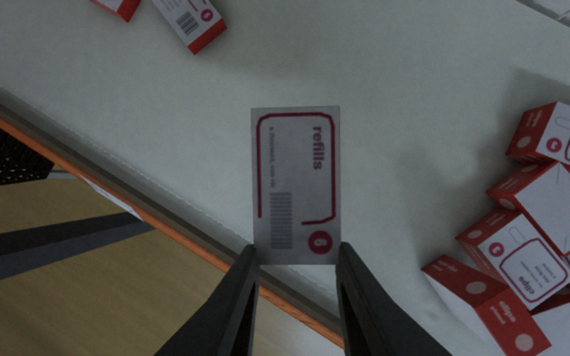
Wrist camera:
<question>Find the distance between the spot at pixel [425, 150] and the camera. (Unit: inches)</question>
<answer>7.0 in</answer>
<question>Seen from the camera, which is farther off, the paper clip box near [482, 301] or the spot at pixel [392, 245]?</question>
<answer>the spot at pixel [392, 245]</answer>
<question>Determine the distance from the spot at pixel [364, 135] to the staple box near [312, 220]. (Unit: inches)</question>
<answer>4.6 in</answer>
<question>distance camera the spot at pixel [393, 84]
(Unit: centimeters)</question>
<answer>17.9 cm</answer>
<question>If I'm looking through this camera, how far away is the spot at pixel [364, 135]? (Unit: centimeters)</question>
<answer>18.0 cm</answer>
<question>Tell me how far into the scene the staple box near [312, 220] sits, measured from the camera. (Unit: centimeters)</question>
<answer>9.1 cm</answer>
